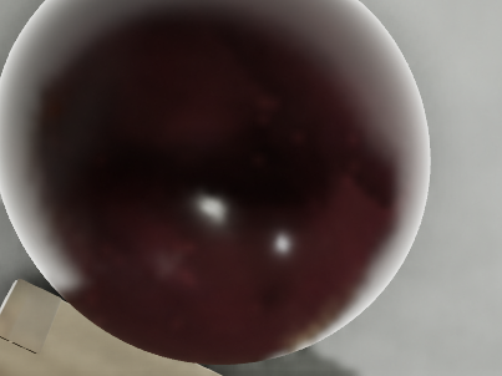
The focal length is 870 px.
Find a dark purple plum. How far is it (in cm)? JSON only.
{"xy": [264, 158], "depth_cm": 8.5}
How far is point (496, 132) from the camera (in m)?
0.135
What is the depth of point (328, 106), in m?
0.088
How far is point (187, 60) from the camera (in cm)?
8.5
